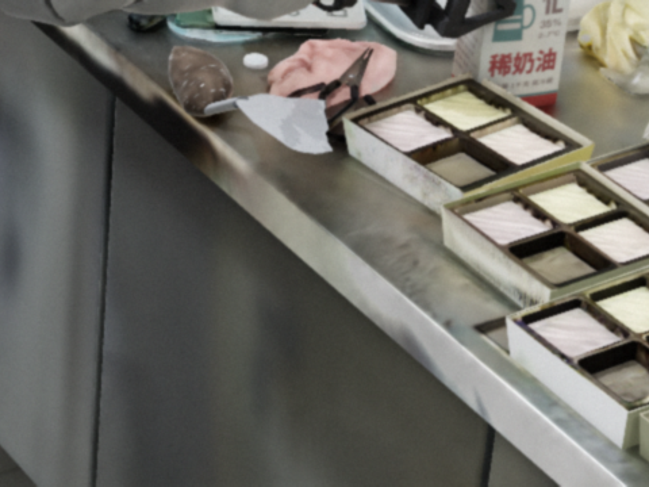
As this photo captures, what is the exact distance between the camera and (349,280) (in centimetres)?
278.6

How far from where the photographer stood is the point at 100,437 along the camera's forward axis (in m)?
3.357

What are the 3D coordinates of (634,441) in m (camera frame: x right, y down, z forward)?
(0.266, 0.170, 2.536)

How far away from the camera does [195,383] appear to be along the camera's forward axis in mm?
3130

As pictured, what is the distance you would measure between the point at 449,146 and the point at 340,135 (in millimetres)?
116

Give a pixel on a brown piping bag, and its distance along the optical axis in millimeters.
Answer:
(210, 75), 2966 millimeters

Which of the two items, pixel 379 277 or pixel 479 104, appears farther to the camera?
pixel 479 104

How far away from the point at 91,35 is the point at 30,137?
0.255m

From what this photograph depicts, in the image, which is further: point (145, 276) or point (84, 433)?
point (84, 433)

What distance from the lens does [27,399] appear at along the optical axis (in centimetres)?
350.2

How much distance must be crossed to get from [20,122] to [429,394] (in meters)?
0.796

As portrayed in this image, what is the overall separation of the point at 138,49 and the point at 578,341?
68.7 centimetres

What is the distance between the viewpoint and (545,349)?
2.588 meters

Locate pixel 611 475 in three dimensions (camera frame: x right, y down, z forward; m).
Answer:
(0.243, 0.196, 2.501)

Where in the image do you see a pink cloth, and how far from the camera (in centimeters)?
[314,57], 306.0 centimeters

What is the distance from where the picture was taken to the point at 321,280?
2859 mm

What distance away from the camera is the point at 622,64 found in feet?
10.203

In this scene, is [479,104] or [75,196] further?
[75,196]

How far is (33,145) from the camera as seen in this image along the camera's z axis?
3331 mm
